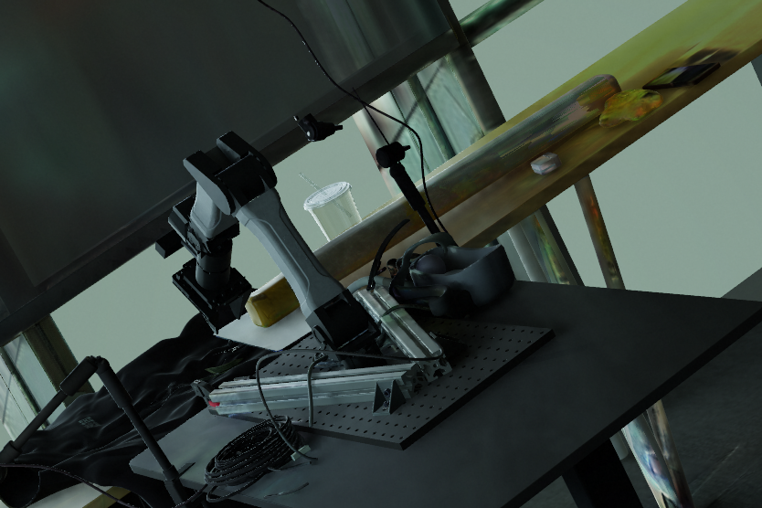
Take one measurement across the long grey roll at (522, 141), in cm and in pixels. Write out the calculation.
True span ≈ 6.8 cm
Edges: (513, 126), (532, 157)
Apparent span = sqrt((532 - 513)^2 + (157 - 126)^2) = 36 px
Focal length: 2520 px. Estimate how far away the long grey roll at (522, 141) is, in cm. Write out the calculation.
Distance from the camera = focal length * true span / apparent span = 2520 * 6.8 / 36 = 476.0 cm
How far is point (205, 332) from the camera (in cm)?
451.8
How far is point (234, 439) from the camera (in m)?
3.810
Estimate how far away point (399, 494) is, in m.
3.435
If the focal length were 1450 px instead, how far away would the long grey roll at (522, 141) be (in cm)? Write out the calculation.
Distance from the camera = focal length * true span / apparent span = 1450 * 6.8 / 36 = 273.9 cm
